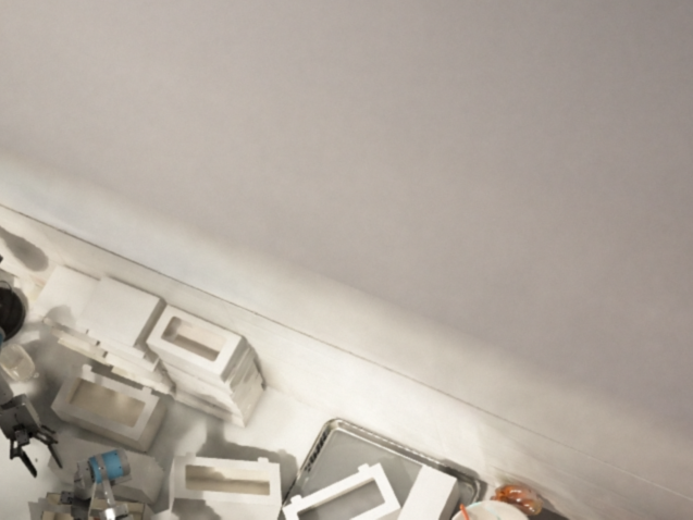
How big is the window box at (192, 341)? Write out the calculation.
True size ≈ 21.3 cm
Edge pixels: (155, 325), (237, 362)
Apparent size = √((237 − 155)² + (362 − 325)²) = 90 px
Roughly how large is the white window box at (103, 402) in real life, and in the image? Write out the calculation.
True size ≈ 26.9 cm
Edge pixels: (61, 386), (160, 425)
Apparent size = √((160 − 61)² + (425 − 386)²) = 106 px
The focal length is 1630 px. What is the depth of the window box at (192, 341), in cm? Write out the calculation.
Distance from the camera = focal length × true size ÷ apparent size = 1630 × 21.3 ÷ 90 = 385.8 cm
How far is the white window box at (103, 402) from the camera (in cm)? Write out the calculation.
Distance from the camera = focal length × true size ÷ apparent size = 1630 × 26.9 ÷ 106 = 413.7 cm
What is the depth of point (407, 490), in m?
3.855
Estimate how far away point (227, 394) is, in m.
3.830
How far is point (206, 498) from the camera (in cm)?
376.1
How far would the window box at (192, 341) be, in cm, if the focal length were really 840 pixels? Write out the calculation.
Distance from the camera = focal length × true size ÷ apparent size = 840 × 21.3 ÷ 90 = 198.8 cm
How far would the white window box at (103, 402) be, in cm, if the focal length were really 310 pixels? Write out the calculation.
Distance from the camera = focal length × true size ÷ apparent size = 310 × 26.9 ÷ 106 = 78.7 cm
